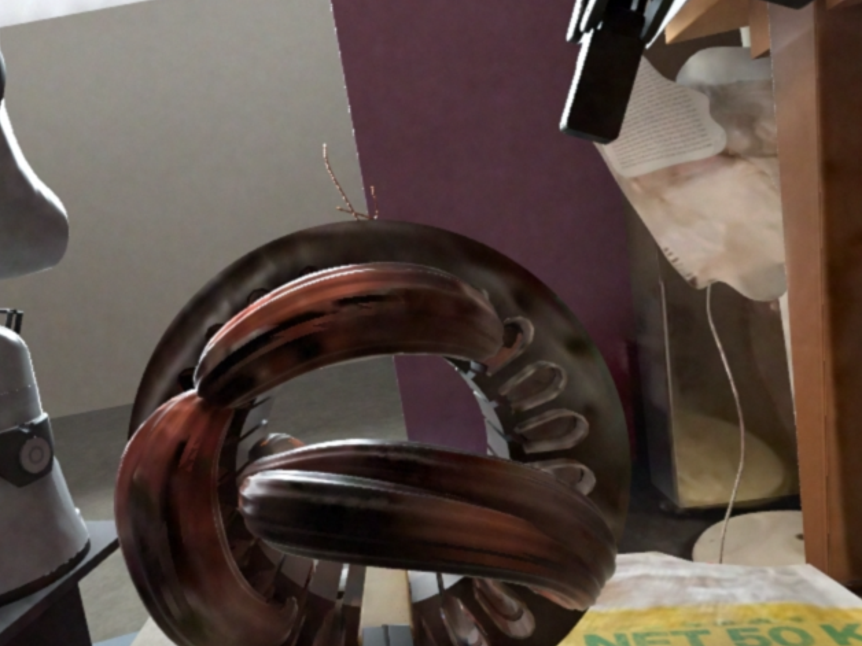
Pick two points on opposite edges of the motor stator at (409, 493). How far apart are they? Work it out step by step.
Real size: about 13.1 cm
Endpoints: (160, 339), (592, 606)
Size in the image = sqrt((592 - 160)^2 + (606 - 339)^2) = 508 px
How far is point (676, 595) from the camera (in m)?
0.38
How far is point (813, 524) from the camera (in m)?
0.51
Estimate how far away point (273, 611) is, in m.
0.15
